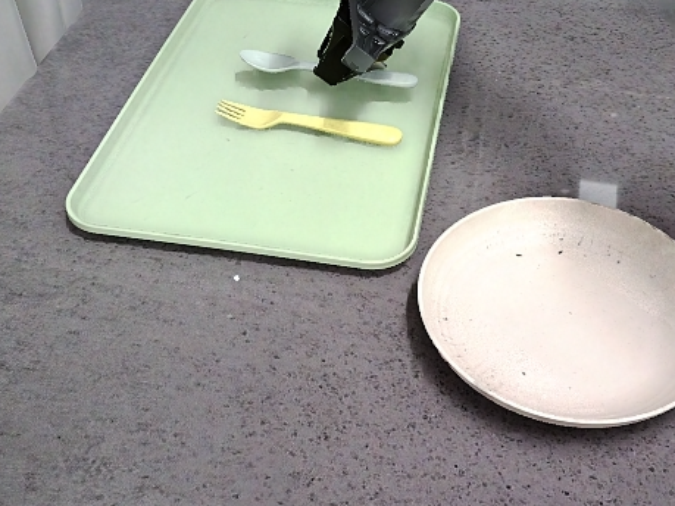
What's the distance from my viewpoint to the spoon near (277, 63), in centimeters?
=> about 77.7 cm
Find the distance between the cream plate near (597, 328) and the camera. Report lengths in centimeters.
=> about 57.6 cm
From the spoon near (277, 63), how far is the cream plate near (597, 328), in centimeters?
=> about 37.2 cm
